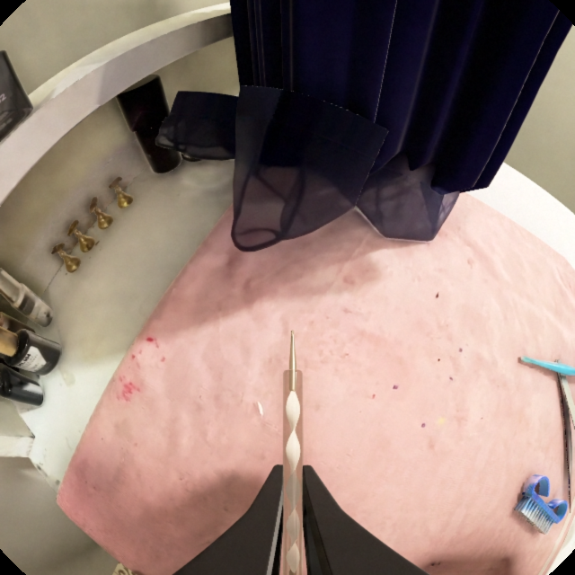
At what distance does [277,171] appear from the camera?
0.340 feet

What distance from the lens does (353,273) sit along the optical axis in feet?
0.52

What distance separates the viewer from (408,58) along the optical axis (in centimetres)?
8.1

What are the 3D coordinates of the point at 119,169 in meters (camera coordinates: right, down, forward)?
(-0.147, -0.104, 0.187)

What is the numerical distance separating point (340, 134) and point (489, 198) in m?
0.20

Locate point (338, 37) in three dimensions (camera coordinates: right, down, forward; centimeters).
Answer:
(2.0, -9.9, 7.2)

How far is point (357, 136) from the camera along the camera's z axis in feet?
0.35

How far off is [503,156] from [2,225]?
1.048 ft

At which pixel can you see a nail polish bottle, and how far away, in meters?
[28, 393], 0.108 meters

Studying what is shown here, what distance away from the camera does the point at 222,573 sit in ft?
0.09

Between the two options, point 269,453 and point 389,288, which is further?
point 389,288

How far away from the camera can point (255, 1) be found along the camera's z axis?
0.08 metres

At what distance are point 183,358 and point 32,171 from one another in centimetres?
16.9

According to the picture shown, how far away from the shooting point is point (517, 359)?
0.13m

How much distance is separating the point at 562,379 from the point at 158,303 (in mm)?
292

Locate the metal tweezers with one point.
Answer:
(565, 403)

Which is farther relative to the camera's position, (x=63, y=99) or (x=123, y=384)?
(x=123, y=384)

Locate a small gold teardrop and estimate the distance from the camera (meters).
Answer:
(101, 218), 0.175 meters

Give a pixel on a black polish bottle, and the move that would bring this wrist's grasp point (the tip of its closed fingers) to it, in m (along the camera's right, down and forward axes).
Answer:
(30, 358), offset (-0.164, -0.027, 0.025)

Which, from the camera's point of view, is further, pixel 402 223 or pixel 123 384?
pixel 402 223

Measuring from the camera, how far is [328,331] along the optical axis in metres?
0.14
